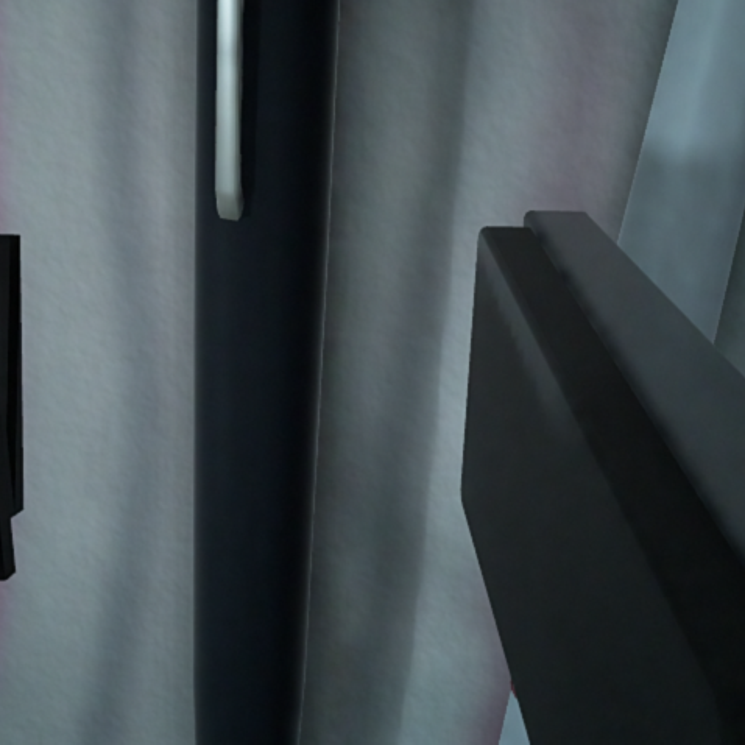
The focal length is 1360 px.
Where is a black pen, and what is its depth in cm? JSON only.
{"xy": [276, 391], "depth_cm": 12.3}
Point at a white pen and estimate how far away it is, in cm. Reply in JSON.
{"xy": [697, 83], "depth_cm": 11.6}
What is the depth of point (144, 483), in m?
0.140
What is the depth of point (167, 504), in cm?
14.1
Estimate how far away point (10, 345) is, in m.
0.083
